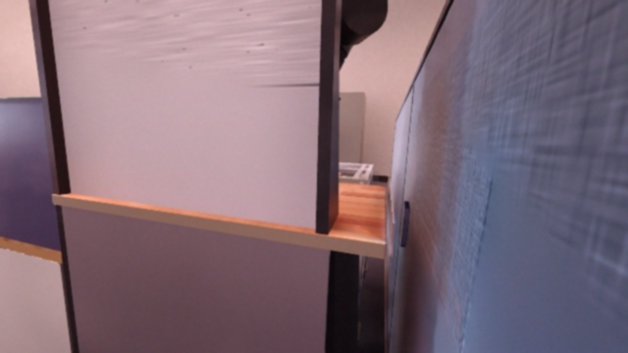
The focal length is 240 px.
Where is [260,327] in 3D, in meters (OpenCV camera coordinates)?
(-0.051, 0.145, 0.228)

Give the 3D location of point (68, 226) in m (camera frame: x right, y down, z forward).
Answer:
(-0.300, 0.061, 0.290)

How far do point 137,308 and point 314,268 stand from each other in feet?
0.75

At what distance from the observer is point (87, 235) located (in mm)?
282

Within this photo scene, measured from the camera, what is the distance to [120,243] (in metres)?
0.27

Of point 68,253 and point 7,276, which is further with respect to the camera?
point 7,276

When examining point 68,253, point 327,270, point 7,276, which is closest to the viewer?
point 327,270

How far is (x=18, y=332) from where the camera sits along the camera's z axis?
1.166 feet

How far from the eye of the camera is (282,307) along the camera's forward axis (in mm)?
218

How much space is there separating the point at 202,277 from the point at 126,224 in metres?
0.11

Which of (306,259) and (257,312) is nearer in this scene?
(306,259)

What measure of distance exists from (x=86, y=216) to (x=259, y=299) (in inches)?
9.13

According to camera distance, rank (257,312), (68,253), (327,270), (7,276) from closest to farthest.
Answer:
(327,270) < (257,312) < (68,253) < (7,276)

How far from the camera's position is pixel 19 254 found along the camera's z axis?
0.33 meters

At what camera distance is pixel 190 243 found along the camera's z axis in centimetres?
23.9

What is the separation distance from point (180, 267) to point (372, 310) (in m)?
0.81

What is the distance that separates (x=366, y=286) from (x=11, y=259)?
0.99m

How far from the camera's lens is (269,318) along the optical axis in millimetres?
224

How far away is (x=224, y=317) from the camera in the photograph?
0.24 metres

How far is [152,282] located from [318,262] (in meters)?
0.20

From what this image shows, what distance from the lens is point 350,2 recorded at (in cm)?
26.2

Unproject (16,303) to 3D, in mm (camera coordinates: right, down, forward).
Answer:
(-433, 185, 346)

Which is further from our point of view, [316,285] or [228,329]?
[228,329]
